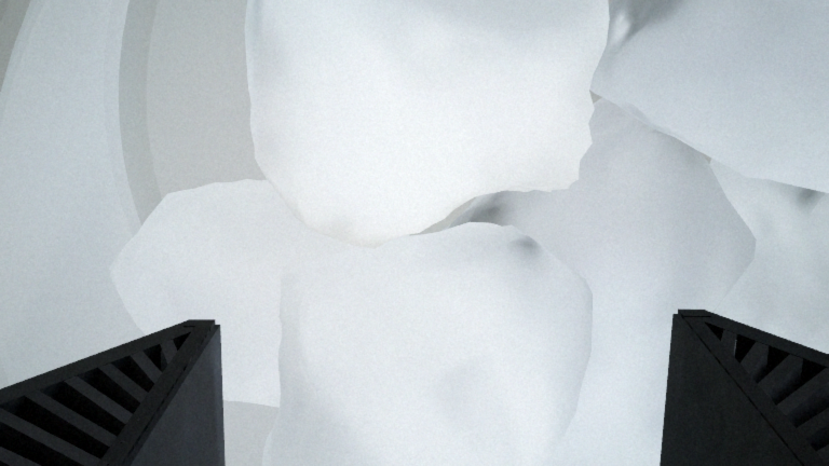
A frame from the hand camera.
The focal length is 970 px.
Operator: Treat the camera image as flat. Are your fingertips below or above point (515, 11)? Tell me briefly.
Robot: The fingertips appear below point (515, 11) in the camera image.
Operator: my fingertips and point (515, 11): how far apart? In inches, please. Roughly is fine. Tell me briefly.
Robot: Something like 2 inches.
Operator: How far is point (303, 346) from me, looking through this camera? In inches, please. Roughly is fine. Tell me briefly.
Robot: 4 inches from the camera.
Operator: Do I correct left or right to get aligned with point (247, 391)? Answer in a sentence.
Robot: Pretty sure it's left.
